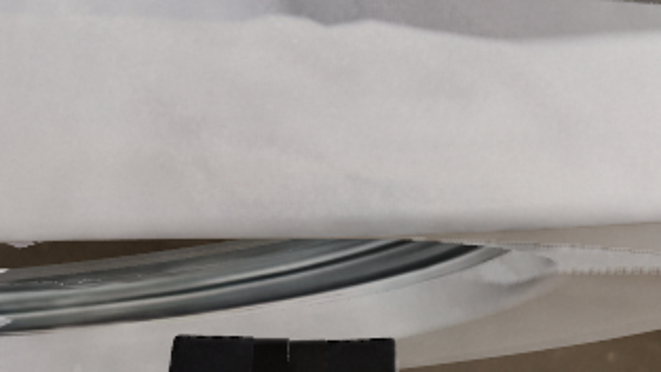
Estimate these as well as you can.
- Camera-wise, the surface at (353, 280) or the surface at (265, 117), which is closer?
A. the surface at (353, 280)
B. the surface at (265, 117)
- B. the surface at (265, 117)
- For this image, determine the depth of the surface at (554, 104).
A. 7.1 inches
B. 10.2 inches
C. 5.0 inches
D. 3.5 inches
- B. 10.2 inches
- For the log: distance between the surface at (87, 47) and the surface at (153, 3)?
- 0.5 inches.
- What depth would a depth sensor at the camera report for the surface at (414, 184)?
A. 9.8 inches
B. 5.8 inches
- A. 9.8 inches
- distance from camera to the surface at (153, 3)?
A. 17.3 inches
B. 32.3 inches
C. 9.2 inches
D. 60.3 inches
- C. 9.2 inches
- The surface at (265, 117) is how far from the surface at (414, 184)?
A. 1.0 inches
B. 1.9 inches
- A. 1.0 inches
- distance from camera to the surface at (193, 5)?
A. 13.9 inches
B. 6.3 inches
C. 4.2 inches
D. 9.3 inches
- D. 9.3 inches
